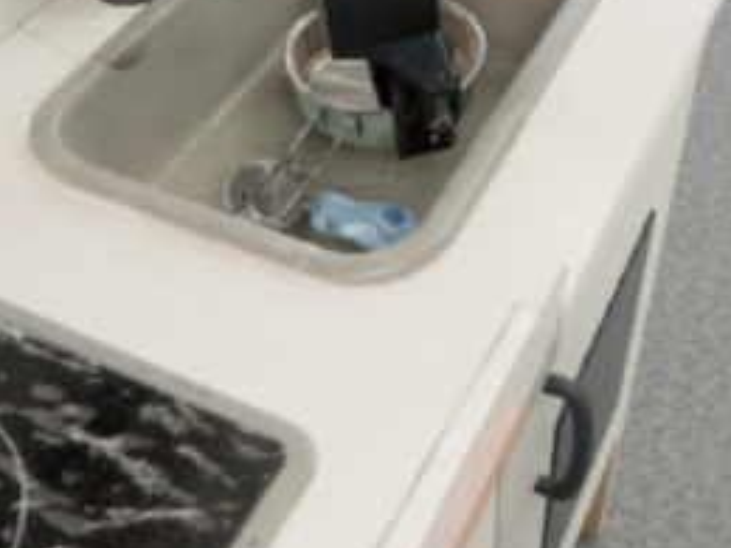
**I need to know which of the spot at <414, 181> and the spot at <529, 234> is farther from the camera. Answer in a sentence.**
From the camera's viewpoint, the farther of the spot at <414, 181> and the spot at <529, 234> is the spot at <414, 181>.

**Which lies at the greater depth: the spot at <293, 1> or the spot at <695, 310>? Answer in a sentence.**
When the spot at <293, 1> and the spot at <695, 310> are compared by camera distance, the farther is the spot at <695, 310>.

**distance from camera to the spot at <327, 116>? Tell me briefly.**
Measured from the camera, the spot at <327, 116> is 18.3in away.

